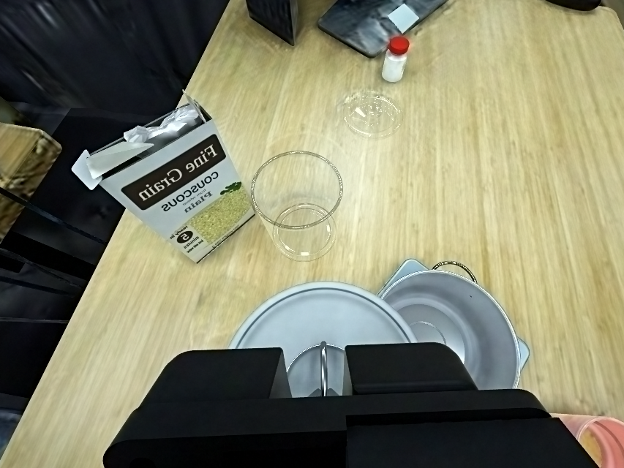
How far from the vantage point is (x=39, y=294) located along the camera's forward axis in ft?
3.886

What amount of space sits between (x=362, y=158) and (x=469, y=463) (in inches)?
15.75

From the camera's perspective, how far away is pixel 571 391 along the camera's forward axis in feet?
0.898

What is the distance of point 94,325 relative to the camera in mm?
330

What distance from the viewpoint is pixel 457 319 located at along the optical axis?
280 millimetres

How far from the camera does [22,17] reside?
1.133m

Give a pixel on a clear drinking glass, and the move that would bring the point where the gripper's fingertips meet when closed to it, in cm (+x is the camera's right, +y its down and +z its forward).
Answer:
[282,199], offset (-4.1, -12.5, 20.5)

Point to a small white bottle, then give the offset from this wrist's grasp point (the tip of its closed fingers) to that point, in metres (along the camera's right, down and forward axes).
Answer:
(393, 66), offset (0.122, -0.345, 0.291)

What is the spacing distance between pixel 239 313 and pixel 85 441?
0.572ft

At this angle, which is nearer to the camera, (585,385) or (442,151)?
(585,385)

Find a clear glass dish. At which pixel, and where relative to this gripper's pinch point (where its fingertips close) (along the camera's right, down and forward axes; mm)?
(364, 119), offset (74, -256, 277)

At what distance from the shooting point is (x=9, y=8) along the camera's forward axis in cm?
111.1

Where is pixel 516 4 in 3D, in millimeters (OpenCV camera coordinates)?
(407, -456, 541)

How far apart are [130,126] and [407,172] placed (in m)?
1.610

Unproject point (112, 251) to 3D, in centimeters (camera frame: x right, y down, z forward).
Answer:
(-23.9, 2.2, 36.5)

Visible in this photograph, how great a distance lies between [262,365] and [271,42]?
598 millimetres

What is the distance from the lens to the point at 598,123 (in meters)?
0.411

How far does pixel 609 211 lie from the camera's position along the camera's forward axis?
35.1 cm

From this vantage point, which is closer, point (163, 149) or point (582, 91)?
point (163, 149)

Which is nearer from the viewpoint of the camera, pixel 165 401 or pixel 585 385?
pixel 165 401
